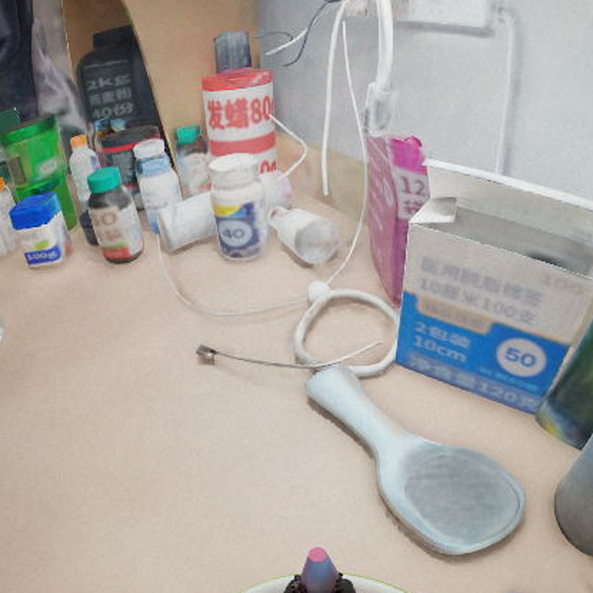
(1) How big is the sideways gap from the hand to the light blue hairbrush near 477,499, and which way? Give it in centimeters. Answer in a sentence.
Solution: To line the gripper up with the light blue hairbrush near 477,499, it needs to move 8.2 cm to the right.
(2) What is the depth gap between the gripper fingertips and the light blue hairbrush near 477,499, along the approach direction only? Give it in centimeters. Answer in a sentence.
Solution: Depth-wise, along the approach, the light blue hairbrush near 477,499 lies in front of the fingers by 10.3 cm.
